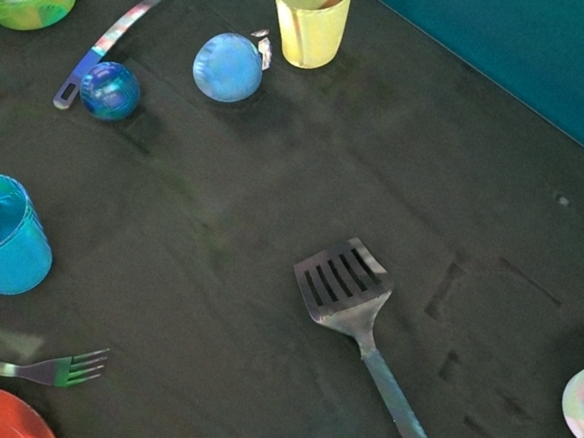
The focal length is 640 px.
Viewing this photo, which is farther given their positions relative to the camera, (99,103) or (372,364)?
(99,103)

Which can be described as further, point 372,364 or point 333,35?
point 333,35

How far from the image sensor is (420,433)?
17.43 inches

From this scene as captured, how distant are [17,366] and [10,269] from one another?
0.074 meters

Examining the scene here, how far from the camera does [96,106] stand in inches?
23.75

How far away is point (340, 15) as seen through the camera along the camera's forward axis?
1.999 ft

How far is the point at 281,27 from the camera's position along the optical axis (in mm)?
638

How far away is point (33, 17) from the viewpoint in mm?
696

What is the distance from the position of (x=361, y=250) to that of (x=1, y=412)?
0.982 feet

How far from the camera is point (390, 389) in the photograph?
1.489ft

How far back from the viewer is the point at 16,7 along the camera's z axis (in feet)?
2.221

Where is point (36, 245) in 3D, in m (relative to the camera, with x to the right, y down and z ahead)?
(-0.198, 0.020, 0.499)

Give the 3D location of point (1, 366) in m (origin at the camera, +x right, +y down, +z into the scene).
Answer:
(-0.222, 0.112, 0.489)

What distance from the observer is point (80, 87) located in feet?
2.001

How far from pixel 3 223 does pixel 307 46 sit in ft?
1.064

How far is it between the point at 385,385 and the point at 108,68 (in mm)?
382

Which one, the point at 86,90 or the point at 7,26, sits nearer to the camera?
the point at 86,90
